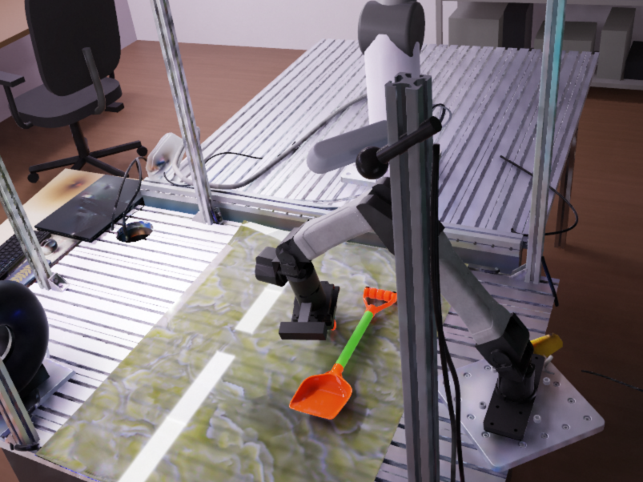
what is distance between the thick grey cable seen at [310, 133] and the surface at [642, 326]
Measure in centimetres. No need to be exact. -> Roughly 134 cm in a straight line.
The surface at [452, 255] or the thick grey cable seen at [310, 133], which one's closer? -> The surface at [452, 255] sits closer.
Say which is nearer to the lens: the surface at [534, 259] or the surface at [642, 326]. -> It's the surface at [534, 259].
From this vantage point, how far off is the surface at [348, 455], in centimetres? No need to be exact. -> 126 cm.
what is distance between the surface at [441, 53] and the surface at [534, 259]
Measure in centimetres. No need to be exact. -> approx 126 cm
Am I right that the surface at [371, 21] is closer to the camera than the surface at [441, 53], or not? Answer yes or no. -> yes
Not the pixel distance, the real one: how far is the surface at [266, 267] from the surface at [348, 455], in centimetres? No need to be exact. -> 38 cm or so.
is the surface at [266, 267] closer than 60 cm to the camera
Answer yes or no. -> no
